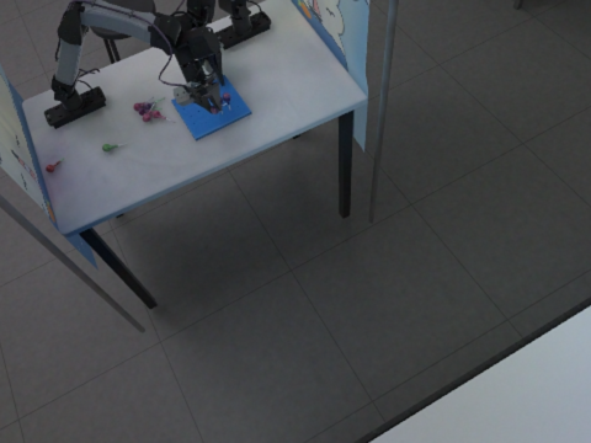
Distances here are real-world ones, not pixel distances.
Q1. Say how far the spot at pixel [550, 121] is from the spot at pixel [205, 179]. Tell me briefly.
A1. Approximately 5.3 feet.

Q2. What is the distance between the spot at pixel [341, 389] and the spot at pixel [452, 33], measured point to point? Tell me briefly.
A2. Somewhere around 6.3 feet.

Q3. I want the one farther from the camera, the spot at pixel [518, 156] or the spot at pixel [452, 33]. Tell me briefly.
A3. That's the spot at pixel [452, 33].

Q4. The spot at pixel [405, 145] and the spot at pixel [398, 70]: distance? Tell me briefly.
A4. My estimate is 1.6 feet.

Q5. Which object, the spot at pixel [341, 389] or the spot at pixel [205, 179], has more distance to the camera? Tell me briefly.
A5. That would be the spot at pixel [205, 179].

